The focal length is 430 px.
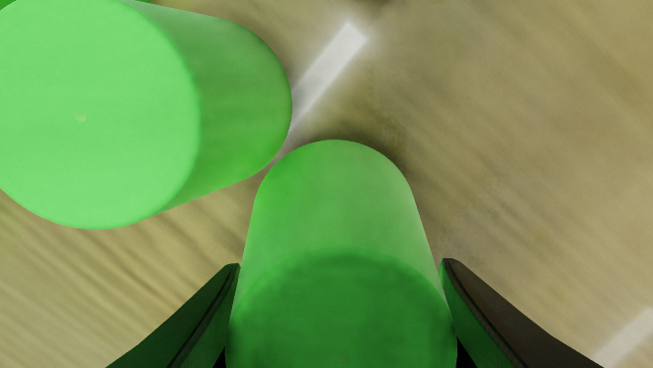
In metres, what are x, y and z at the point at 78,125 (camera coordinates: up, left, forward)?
(0.011, 0.045, 0.078)

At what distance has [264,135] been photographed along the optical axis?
126mm

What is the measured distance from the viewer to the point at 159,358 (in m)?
0.063

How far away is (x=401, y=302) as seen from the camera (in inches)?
2.97

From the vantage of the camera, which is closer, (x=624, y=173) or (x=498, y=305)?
(x=498, y=305)

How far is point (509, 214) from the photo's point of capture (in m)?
0.169

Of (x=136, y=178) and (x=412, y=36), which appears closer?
(x=136, y=178)

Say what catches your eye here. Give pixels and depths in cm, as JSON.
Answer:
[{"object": "green cup", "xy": [330, 240], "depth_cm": 7.7}]

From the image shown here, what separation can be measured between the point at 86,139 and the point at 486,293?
0.261 ft

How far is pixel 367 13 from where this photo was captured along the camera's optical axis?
154 millimetres

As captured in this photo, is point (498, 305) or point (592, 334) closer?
point (498, 305)

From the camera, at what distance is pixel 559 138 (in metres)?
0.162

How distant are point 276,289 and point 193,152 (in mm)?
29

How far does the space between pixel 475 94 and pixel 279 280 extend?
11.8 centimetres

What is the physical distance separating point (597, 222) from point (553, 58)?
6.7 cm

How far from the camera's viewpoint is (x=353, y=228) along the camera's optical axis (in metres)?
0.082

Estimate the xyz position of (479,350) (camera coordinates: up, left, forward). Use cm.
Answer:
(-2.8, -2.6, 7.1)

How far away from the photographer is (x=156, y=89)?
0.253 ft
